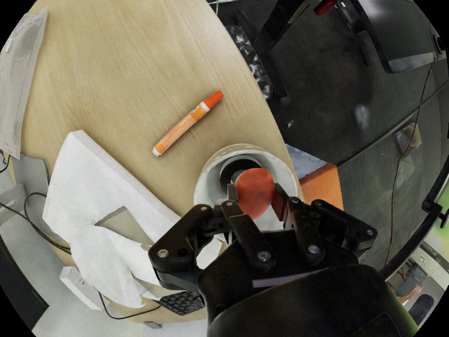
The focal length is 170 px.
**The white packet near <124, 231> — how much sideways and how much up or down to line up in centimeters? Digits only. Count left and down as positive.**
[+19.7, +10.4]

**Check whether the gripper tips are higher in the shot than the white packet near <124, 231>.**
yes

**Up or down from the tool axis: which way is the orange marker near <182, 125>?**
up

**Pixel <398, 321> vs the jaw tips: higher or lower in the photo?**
lower

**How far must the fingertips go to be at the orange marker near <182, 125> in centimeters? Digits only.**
13.5

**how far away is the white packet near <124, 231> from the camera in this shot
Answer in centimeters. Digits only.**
25.0

